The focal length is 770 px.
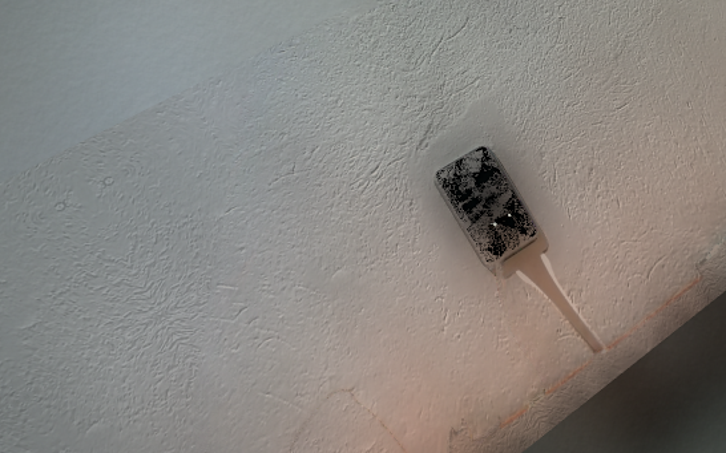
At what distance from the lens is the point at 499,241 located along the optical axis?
0.771 m

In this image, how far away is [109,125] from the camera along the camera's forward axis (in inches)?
27.01

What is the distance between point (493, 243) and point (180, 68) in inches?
13.63

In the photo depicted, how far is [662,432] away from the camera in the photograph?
78.1cm

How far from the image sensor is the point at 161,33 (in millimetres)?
715

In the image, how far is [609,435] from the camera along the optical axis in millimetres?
764

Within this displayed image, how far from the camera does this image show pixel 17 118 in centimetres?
66.5

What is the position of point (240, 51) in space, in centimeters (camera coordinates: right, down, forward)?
(-11.7, -16.6, 73.3)

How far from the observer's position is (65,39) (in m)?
0.690

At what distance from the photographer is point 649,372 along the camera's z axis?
0.790 metres

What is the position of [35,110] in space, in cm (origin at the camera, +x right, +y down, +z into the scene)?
(-28.5, -10.0, 67.1)

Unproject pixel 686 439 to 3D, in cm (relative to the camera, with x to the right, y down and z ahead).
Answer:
(33.5, 22.0, 78.8)

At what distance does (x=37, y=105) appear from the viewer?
2.206 ft
